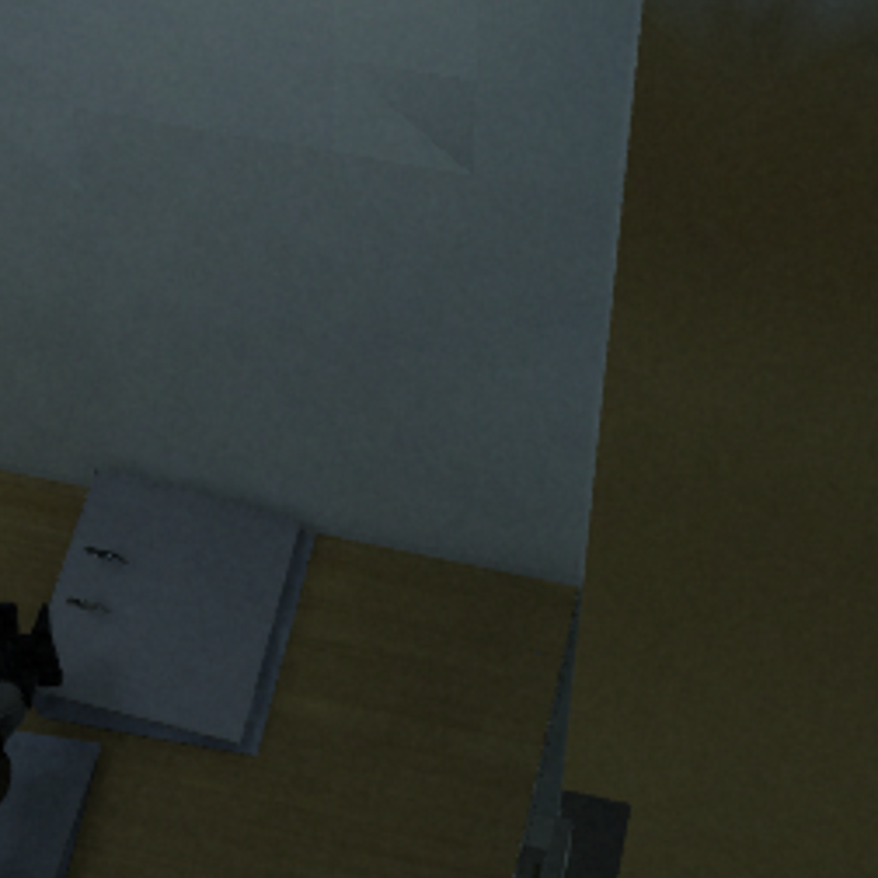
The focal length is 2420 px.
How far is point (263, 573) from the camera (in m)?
3.19
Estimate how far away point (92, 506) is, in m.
3.22
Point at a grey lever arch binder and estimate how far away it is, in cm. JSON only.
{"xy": [137, 660], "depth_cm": 307.7}
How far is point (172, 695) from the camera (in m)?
3.05
